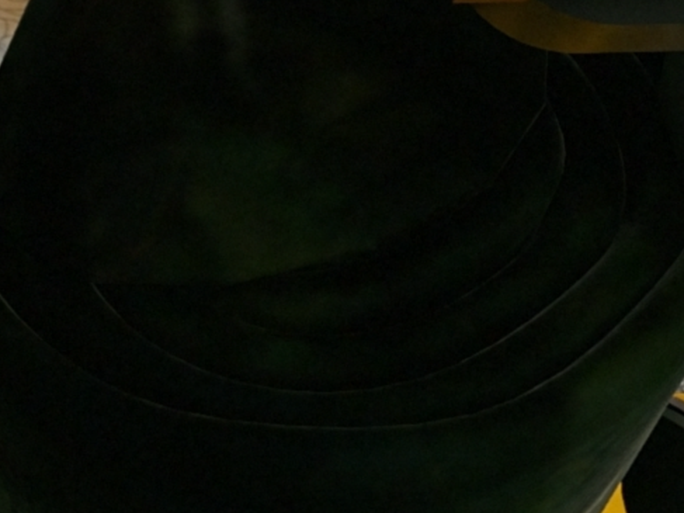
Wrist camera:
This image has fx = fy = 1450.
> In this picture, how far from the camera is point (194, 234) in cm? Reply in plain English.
The depth is 11.4cm.
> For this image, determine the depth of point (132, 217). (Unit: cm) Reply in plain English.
Approximately 11.5cm.
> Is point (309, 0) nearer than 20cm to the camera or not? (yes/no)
yes
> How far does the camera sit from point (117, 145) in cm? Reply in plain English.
11.8cm, roughly.
